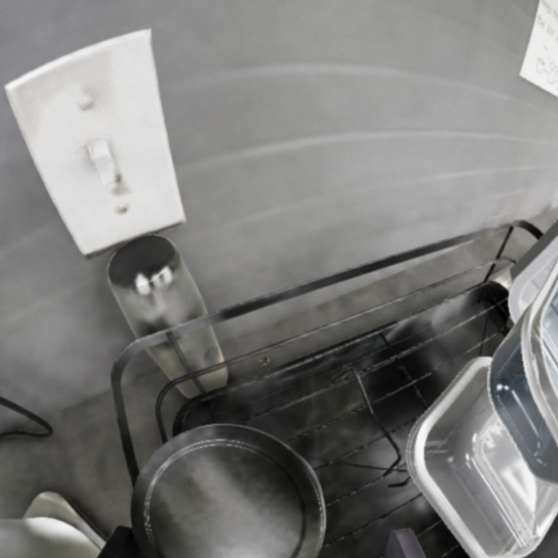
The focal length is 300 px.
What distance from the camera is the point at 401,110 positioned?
7.13 inches

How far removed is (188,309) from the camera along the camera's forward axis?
166 millimetres

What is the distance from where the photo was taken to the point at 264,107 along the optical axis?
0.478 feet

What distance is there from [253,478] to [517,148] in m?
0.43

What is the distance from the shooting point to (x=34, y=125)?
3.51 inches

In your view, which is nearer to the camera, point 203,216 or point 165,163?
point 165,163

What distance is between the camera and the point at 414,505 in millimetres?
175

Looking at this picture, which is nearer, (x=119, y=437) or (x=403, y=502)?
(x=403, y=502)

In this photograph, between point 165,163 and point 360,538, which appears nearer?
point 165,163

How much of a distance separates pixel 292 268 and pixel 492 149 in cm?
26.2

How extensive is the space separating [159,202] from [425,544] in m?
0.31

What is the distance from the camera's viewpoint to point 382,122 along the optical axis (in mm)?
183

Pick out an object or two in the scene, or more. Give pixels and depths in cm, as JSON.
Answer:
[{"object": "black wire dish rack", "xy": [132, 461], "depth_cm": 11.3}, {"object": "dark cup", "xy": [200, 507], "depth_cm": 6.7}, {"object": "black cord", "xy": [41, 422], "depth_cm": 18.9}, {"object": "shiny rounded container", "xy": [156, 268], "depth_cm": 14.2}]

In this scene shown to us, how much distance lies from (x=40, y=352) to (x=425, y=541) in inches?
13.49

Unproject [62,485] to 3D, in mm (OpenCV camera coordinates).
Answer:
(-212, 189, 186)

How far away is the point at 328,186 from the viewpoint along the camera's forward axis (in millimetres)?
209

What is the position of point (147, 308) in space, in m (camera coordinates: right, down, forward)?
(-0.068, 0.014, 0.145)

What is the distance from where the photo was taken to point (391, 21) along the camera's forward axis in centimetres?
12.6
